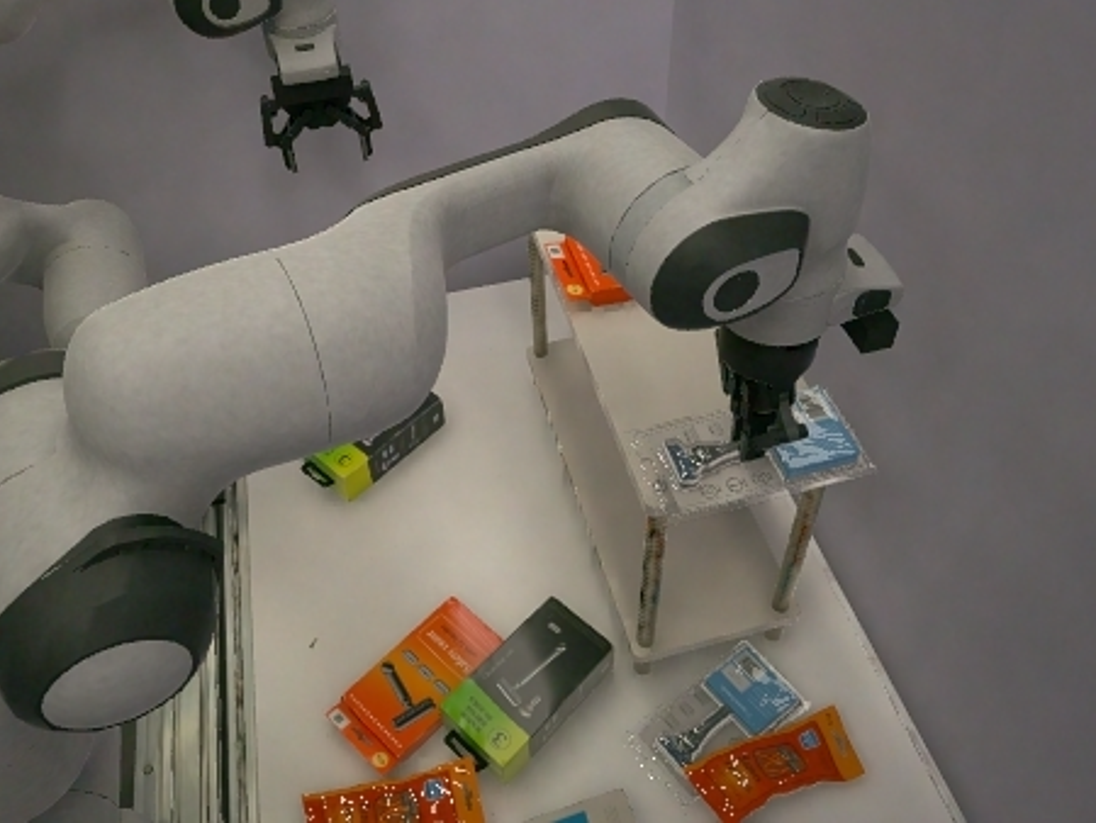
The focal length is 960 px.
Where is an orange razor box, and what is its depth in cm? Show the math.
Location: (415, 673)
Opposite edges: (354, 747), (480, 621)
Size in the image = √((480 - 354)² + (747 - 621)²) = 178 px
Physical size ≈ 19.6 cm
Distance from the camera = focal length × physical size / size in the image = 960 × 19.6 / 178 = 105.7 cm
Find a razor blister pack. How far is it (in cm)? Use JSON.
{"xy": [695, 471], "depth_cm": 81.3}
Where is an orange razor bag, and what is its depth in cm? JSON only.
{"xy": [756, 758], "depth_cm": 101.1}
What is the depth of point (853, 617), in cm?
116.3
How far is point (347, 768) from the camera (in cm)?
104.9
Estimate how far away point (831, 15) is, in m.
0.948
